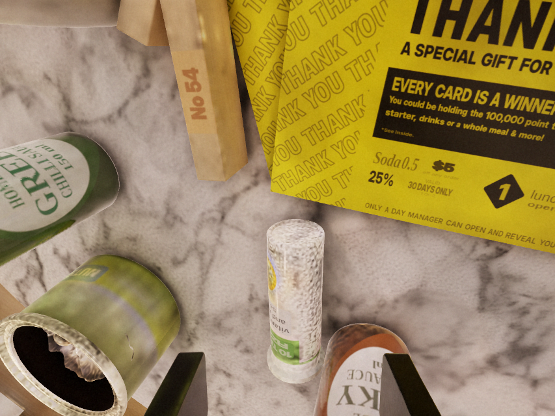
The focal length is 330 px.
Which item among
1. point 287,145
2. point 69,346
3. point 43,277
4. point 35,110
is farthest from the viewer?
point 43,277

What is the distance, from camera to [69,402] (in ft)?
0.73

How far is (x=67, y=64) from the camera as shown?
17.9 cm

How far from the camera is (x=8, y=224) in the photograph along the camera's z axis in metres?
0.14

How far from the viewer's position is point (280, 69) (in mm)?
143

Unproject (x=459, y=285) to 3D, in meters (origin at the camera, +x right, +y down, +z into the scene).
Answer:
(0.092, 0.039, 0.164)

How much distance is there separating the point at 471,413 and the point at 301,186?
0.584 feet

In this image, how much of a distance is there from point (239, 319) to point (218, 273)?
0.124 ft

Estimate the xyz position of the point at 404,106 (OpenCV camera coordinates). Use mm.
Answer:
(50, -40, 129)

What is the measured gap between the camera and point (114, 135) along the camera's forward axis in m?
0.19

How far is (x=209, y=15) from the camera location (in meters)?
0.13

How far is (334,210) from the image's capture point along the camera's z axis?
167 mm

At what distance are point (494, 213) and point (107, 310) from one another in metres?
0.21

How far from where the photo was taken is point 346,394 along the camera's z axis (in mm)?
152

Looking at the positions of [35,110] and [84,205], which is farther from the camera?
[35,110]

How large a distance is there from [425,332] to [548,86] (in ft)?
0.44

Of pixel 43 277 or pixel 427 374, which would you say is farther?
pixel 43 277
